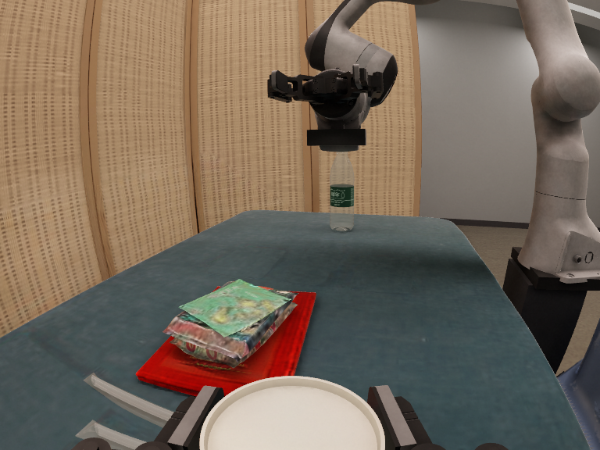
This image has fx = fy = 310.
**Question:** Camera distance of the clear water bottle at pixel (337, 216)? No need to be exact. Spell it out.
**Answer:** Seventy-eight centimetres

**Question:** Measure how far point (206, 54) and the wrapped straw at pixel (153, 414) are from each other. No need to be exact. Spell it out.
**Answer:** One hundred twenty-eight centimetres

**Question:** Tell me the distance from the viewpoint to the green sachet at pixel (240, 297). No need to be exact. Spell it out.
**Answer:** Thirty-five centimetres

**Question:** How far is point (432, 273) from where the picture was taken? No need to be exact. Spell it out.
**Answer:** Fifty-one centimetres

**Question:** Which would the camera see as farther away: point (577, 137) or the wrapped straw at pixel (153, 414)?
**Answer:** Point (577, 137)

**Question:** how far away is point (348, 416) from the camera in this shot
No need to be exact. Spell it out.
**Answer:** Eight centimetres

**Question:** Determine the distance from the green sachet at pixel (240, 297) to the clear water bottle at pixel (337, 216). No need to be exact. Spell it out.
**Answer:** Forty-eight centimetres

